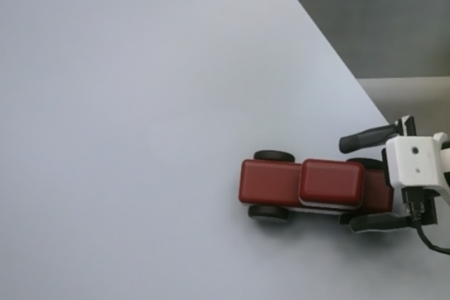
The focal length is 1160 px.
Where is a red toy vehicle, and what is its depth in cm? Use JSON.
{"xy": [316, 187], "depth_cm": 119.1}
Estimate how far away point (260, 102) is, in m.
1.296
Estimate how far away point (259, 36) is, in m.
1.305
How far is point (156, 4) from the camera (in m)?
1.317
